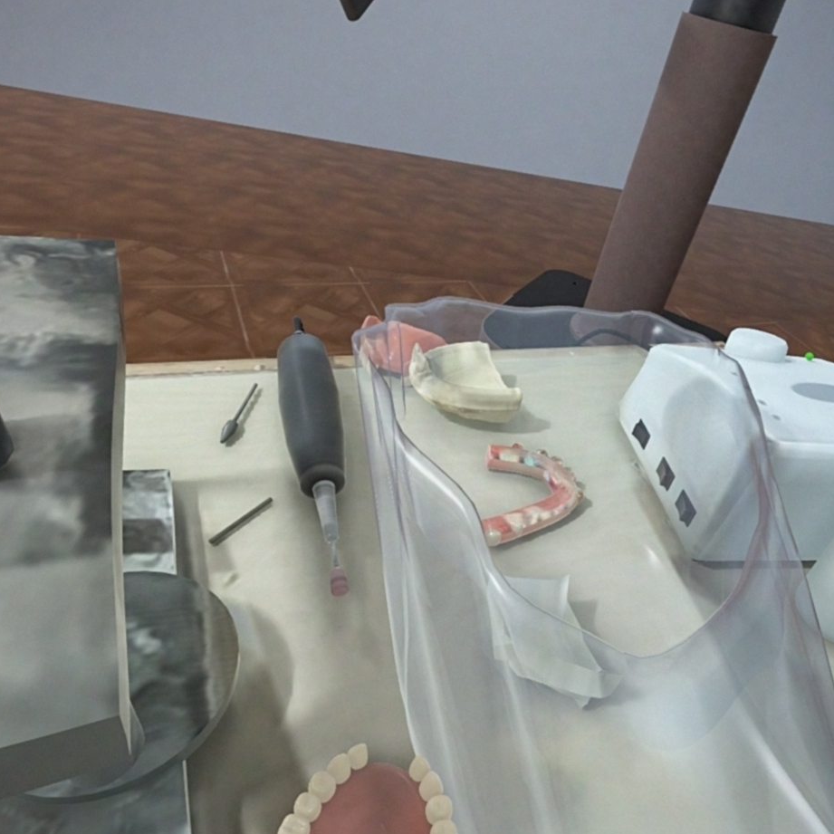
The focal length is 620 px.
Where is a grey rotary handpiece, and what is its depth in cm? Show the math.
Location: (316, 401)
Opposite edges: (293, 468), (345, 459)
Apparent span = √((345 − 293)² + (468 − 459)²) = 53 px
Physical span ≈ 2.3 cm
Distance = focal length × physical span / apparent span = 620 × 2.3 / 53 = 26.9 cm
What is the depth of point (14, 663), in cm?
8.1
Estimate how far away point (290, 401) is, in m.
0.299
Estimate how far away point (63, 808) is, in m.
0.162
